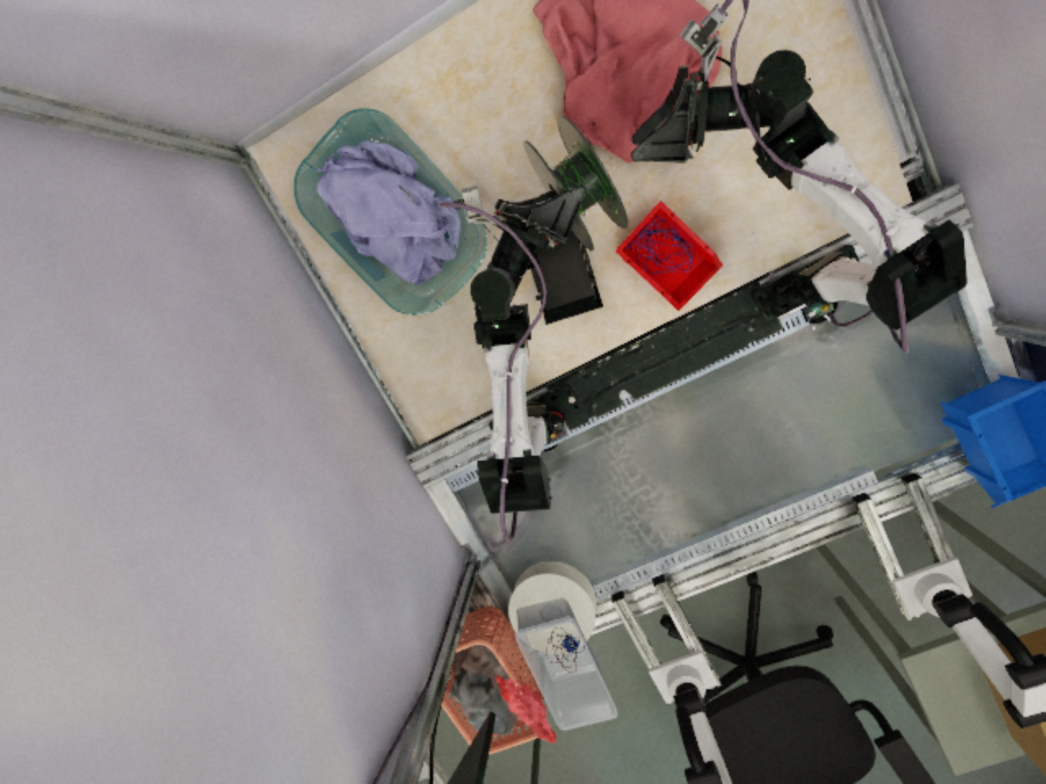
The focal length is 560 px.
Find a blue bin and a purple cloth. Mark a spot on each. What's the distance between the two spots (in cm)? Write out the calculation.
Blue bin: pixel (1007, 454), depth ≈ 115.8 cm
Purple cloth: pixel (373, 218), depth ≈ 108.9 cm
Difference in the image plane ≈ 138.1 cm
Depth difference = 115.8 - 108.9 = 6.9 cm
Total distance = sqrt(difference in the image plane^2 + depth difference^2) = sqrt(138.1^2 + 6.9^2) = 138.3 cm
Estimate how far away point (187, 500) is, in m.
0.692
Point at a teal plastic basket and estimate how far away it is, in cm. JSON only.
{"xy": [438, 291], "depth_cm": 116.8}
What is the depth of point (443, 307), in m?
1.189
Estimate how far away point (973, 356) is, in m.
1.150
